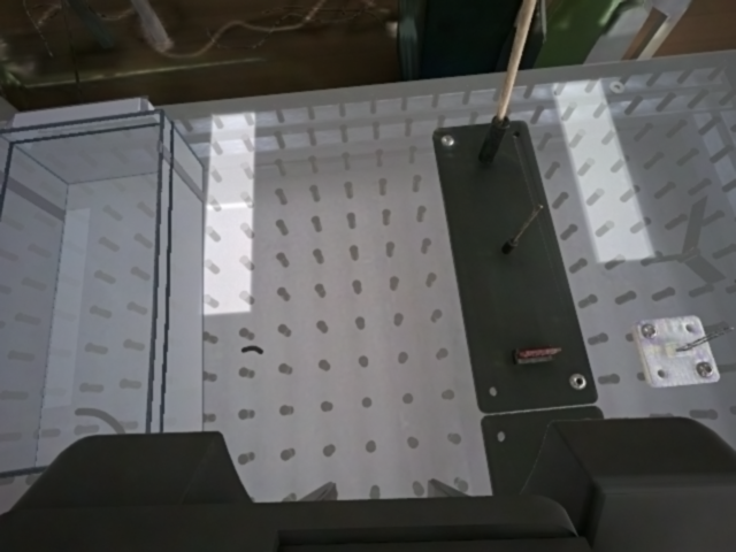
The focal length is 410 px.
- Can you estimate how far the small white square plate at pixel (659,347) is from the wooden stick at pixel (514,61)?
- 0.186 m.
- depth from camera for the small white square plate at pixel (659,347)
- 0.244 m.
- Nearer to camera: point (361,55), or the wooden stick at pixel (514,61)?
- The wooden stick at pixel (514,61).
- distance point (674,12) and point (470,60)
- 0.393 m.
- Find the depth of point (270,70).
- 1.306 m.
